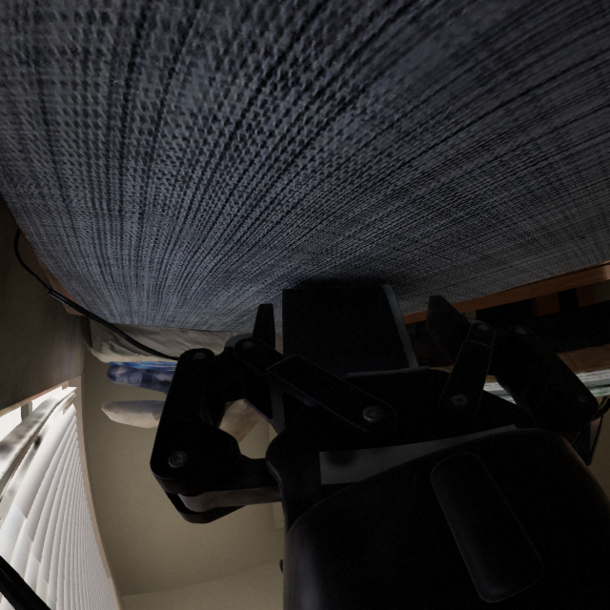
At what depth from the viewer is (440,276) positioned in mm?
194

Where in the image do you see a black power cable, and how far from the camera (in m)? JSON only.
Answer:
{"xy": [102, 322], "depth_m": 0.164}

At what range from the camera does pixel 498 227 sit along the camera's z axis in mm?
117

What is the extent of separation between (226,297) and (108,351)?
42.3cm

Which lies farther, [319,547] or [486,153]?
[486,153]

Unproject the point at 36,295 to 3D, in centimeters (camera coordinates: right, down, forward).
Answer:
(-43.1, -1.5, 35.5)

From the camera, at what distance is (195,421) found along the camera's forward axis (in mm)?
76

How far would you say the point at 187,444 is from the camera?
0.224 feet

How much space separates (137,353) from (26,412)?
388 millimetres

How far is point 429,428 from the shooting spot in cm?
7.4

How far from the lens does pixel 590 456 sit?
42.9 cm

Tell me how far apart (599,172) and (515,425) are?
93 millimetres

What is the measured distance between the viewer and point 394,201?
0.101 m

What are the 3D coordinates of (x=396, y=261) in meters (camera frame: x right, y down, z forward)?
(0.051, -0.024, 0.164)

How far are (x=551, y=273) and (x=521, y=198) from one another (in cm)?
14.2

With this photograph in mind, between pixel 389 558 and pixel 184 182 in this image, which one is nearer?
pixel 389 558

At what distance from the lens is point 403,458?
0.064 metres

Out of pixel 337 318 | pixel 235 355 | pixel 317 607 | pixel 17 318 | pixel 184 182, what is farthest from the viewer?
pixel 17 318
